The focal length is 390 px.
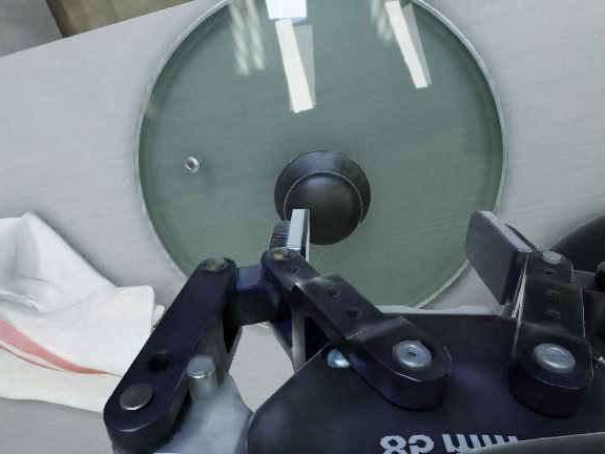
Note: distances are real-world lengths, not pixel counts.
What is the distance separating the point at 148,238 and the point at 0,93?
0.415 feet

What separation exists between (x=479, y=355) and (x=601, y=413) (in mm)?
22

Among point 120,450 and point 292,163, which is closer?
point 120,450

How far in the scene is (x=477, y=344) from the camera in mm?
84

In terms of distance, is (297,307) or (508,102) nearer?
(297,307)

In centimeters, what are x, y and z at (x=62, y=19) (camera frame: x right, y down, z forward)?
(-63.6, -55.0, 104.8)

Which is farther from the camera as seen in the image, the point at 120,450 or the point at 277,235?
the point at 277,235

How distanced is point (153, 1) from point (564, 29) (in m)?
1.082

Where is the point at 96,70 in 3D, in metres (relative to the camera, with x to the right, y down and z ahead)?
(-0.127, -0.096, 0.243)

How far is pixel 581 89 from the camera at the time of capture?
240 mm

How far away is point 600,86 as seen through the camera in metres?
0.239

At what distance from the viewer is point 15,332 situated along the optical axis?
25.4cm

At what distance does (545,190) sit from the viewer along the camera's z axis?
0.268 meters

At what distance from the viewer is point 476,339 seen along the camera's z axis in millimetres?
85

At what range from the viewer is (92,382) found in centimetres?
32.8

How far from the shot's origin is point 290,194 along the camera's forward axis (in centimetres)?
21.6

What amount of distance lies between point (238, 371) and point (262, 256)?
10.18 inches
